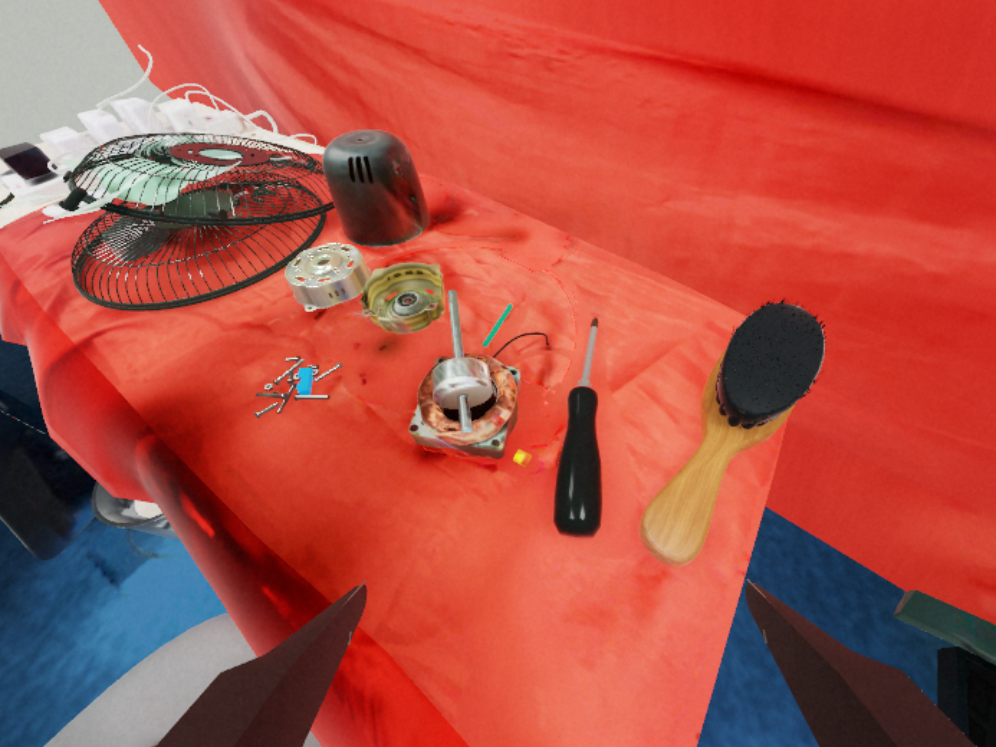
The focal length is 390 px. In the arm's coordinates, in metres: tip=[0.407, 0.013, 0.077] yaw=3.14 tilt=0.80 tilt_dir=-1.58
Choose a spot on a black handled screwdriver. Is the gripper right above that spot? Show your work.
Black handled screwdriver: at (575, 497)
Going straight down, the gripper lands at: (547, 623)
Gap right in the picture ≈ 0.018 m
Gap up in the picture ≈ 0.060 m
Picture right, in the arm's axes = (cos(yaw), sin(yaw)) = (cos(3.14), sin(3.14)) = (-1.000, 0.002)
Picture up, in the arm's axes = (-sin(yaw), cos(yaw)) = (-0.002, -1.000)
Move = gap right × picture right + gap up × picture up = 0.018 × (-1.000, 0.002) + 0.060 × (-0.002, -1.000) = (-0.018, -0.060) m
Target = tip + move = (0.407, 0.013) + (-0.018, -0.060) = (0.389, -0.047) m
Length of the move = √((-0.018)² + (-0.060)²) = 0.063 m
Lined up (within 0.02 m)? 0.063 ≥ 0.02, so no
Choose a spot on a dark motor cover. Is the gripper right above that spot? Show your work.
Dark motor cover: at (371, 197)
Going straight down, the gripper lands at: (547, 623)
Gap right in the picture ≈ -0.195 m
Gap up in the picture ≈ 0.373 m
Picture right, in the arm's axes = (cos(yaw), sin(yaw)) = (cos(3.14), sin(3.14)) = (-1.000, 0.002)
Picture up, in the arm's axes = (-sin(yaw), cos(yaw)) = (-0.002, -1.000)
Move = gap right × picture right + gap up × picture up = -0.195 × (-1.000, 0.002) + 0.373 × (-0.002, -1.000) = (0.194, -0.373) m
Target = tip + move = (0.407, 0.013) + (0.194, -0.373) = (0.601, -0.360) m
Length of the move = √(0.194² + (-0.373)²) = 0.420 m
Lined up (within 0.02 m)? 0.420 ≥ 0.02, so no
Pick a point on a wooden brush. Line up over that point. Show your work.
Wooden brush: at (763, 352)
Going straight down, the gripper lands at: (547, 623)
Gap right in the picture ≈ 0.171 m
Gap up in the picture ≈ 0.162 m
Picture right, in the arm's axes = (cos(yaw), sin(yaw)) = (cos(3.14), sin(3.14)) = (-1.000, 0.002)
Picture up, in the arm's axes = (-sin(yaw), cos(yaw)) = (-0.002, -1.000)
Move = gap right × picture right + gap up × picture up = 0.171 × (-1.000, 0.002) + 0.162 × (-0.002, -1.000) = (-0.171, -0.162) m
Target = tip + move = (0.407, 0.013) + (-0.171, -0.162) = (0.236, -0.149) m
Length of the move = √((-0.171)² + (-0.162)²) = 0.236 m
Lined up to begin with (within 0.02 m)? 0.236 ≥ 0.02, so no
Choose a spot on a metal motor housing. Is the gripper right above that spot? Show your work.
Metal motor housing: at (349, 282)
Going straight down, the gripper lands at: (547, 623)
Gap right in the picture ≈ -0.204 m
Gap up in the picture ≈ 0.283 m
Picture right, in the arm's axes = (cos(yaw), sin(yaw)) = (cos(3.14), sin(3.14)) = (-1.000, 0.002)
Picture up, in the arm's axes = (-sin(yaw), cos(yaw)) = (-0.002, -1.000)
Move = gap right × picture right + gap up × picture up = -0.204 × (-1.000, 0.002) + 0.283 × (-0.002, -1.000) = (0.203, -0.283) m
Target = tip + move = (0.407, 0.013) + (0.203, -0.283) = (0.610, -0.270) m
Length of the move = √(0.203² + (-0.283)²) = 0.348 m
Lined up (within 0.02 m)? 0.348 ≥ 0.02, so no
